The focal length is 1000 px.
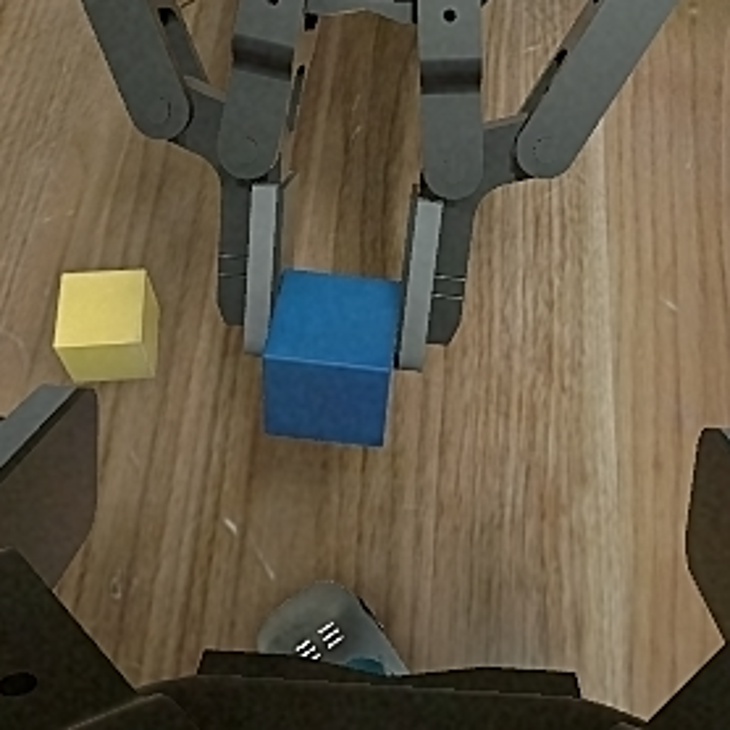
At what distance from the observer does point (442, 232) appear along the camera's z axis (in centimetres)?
20.5

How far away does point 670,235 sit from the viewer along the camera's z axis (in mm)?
354

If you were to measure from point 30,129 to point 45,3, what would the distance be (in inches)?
2.59

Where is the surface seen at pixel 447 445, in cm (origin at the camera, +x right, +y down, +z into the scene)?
(2.7, 2.4, 32.0)

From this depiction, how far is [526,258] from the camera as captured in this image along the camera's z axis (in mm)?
349

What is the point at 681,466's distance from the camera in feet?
1.040

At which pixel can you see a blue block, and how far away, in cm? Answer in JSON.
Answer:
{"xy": [345, 342], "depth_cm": 19.9}

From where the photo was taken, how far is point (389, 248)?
0.351 m

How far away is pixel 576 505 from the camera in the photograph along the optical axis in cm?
31.2

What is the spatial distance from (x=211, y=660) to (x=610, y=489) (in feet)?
0.802

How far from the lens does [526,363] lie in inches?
13.07

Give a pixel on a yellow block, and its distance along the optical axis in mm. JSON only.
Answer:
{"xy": [90, 342], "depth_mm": 306}

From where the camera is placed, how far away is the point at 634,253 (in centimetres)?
35.0

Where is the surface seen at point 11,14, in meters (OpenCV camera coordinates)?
(-0.142, -0.143, 0.398)
